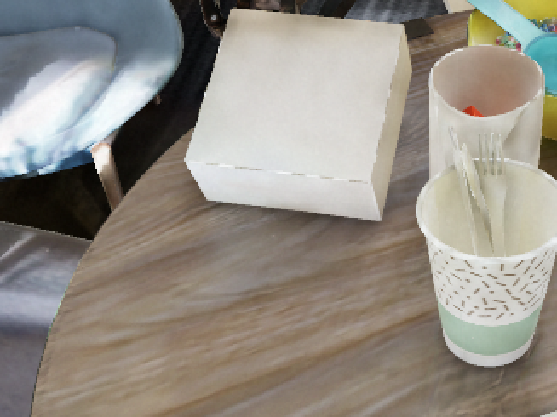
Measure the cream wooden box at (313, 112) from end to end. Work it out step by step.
Real size ≈ 14.2 cm
Edge pixels: (202, 99), (400, 123)
Size in pixels = √((400 - 202)² + (123 - 99)²) = 199 px
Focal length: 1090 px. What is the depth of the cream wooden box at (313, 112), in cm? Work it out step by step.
Distance = focal length · real size / size in pixels = 1090 · 14.2 / 199 = 77.8 cm
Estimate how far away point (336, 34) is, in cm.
79.4
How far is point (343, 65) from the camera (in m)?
0.781
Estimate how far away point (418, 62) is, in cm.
93.3
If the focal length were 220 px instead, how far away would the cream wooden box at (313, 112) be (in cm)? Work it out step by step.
Distance = focal length · real size / size in pixels = 220 · 14.2 / 199 = 15.7 cm
